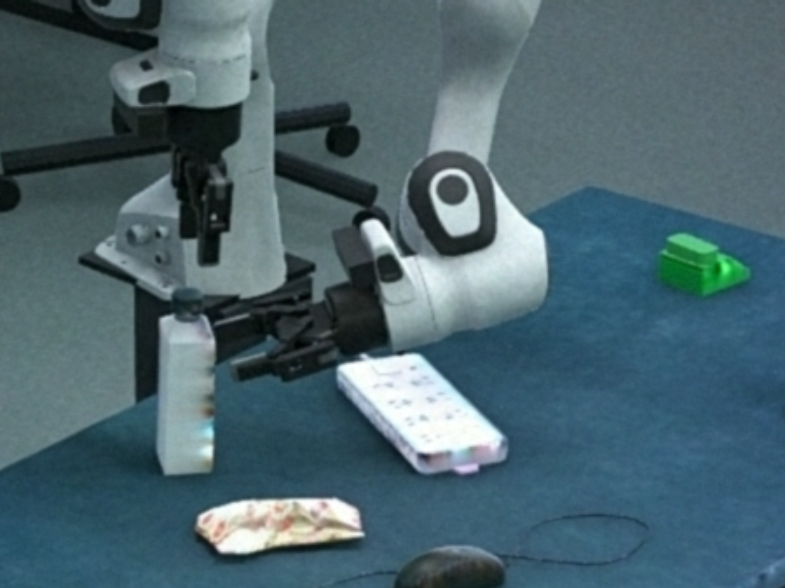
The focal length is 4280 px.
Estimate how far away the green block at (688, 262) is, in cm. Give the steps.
True size ≈ 9.7 cm
Edges: (659, 252), (741, 281)
Size in the image = √((741 − 659)² + (281 − 252)²) = 87 px
Depth = focal length × true size ÷ size in the image = 4280 × 9.7 ÷ 87 = 477.2 cm
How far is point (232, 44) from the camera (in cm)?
406.1
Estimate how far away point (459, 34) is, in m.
4.32
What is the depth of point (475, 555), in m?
4.05
